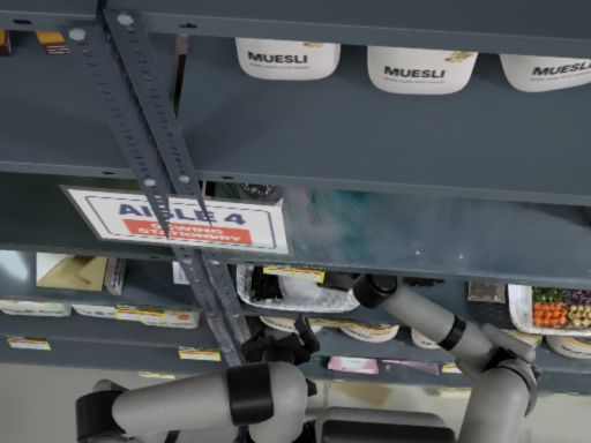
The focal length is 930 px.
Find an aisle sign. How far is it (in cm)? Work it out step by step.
Location: (97, 209)
Edges: (78, 211), (290, 230)
Apparent size = √((290 - 78)² + (230 - 211)²) = 213 px
True size ≈ 31.5 cm
Distance from the camera = focal length · true size / apparent size = 930 · 31.5 / 213 = 137.5 cm
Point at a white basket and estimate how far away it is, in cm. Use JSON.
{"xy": [521, 299], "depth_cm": 189.7}
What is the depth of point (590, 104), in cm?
120.2
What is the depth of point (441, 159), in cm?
118.1
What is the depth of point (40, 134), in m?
1.215
